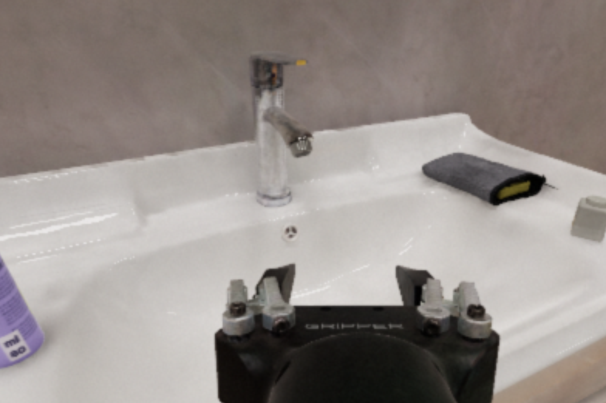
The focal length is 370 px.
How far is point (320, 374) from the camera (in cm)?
8.3
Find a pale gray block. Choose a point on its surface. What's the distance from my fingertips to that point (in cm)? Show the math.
Where the fingertips would meet: pixel (346, 267), depth: about 23.6 cm
Pale gray block: pixel (588, 224), depth: about 42.9 cm
Forward = object depth - fingertip depth = 42.9 - 23.6 = 19.3 cm
Right of the fingertips: about 29.1 cm
Down from the fingertips: about -4.3 cm
Straight-line distance = sqrt(forward^2 + right^2 + down^2) = sqrt(19.3^2 + 29.1^2 + (-4.3)^2) = 35.2 cm
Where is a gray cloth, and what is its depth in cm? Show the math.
Pixel: (464, 176)
Edges: (425, 163), (534, 194)
Apparent span = sqrt((534 - 425)^2 + (194 - 163)^2) = 113 px
Physical span: about 16.8 cm
Depth = focal length * physical span / apparent span = 370 * 16.8 / 113 = 55.0 cm
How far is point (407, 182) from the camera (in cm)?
61.1
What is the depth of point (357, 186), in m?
0.60
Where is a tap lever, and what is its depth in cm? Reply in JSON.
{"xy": [260, 65], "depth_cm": 43.3}
